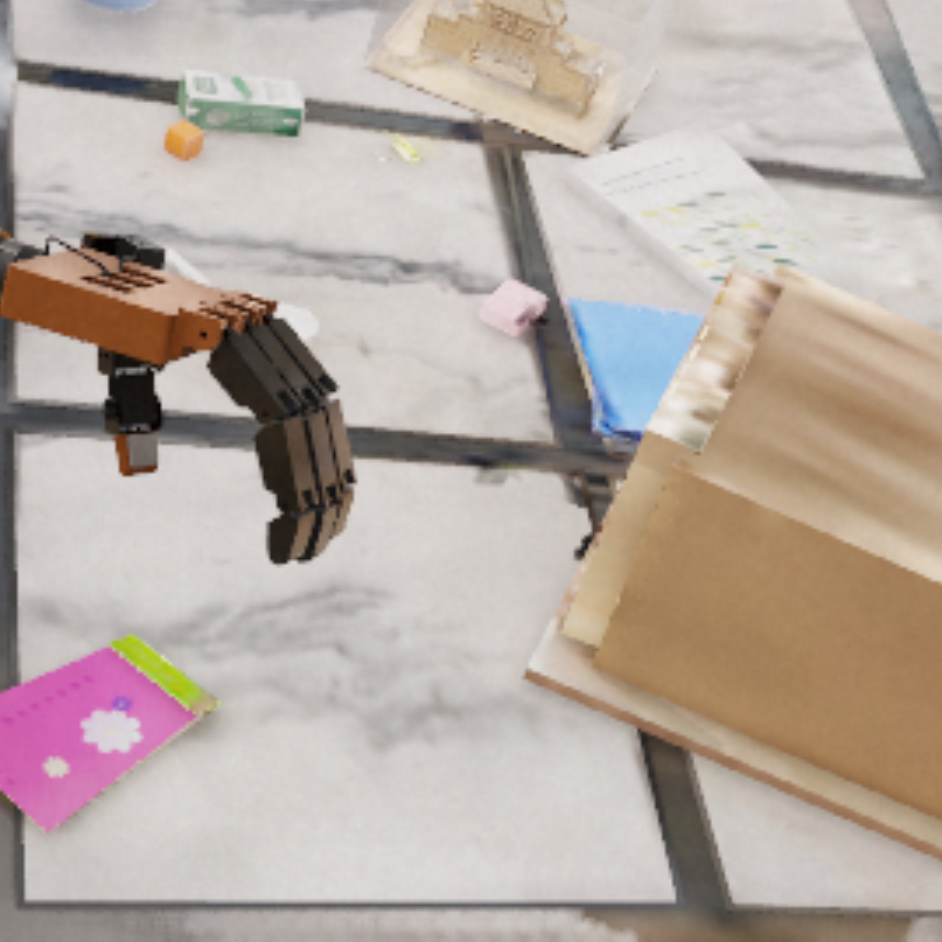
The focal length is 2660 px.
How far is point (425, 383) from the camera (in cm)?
265.1
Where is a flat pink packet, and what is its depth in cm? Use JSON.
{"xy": [89, 747], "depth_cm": 213.7}
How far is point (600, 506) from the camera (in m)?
2.579
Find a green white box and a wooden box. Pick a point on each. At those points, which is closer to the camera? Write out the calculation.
Green white box: at (253, 99), depth ≈ 289.8 cm
Wooden box: at (842, 485), depth ≈ 227.0 cm
Depths: 227.0 < 289.8
Closer: wooden box
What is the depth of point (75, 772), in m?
2.112
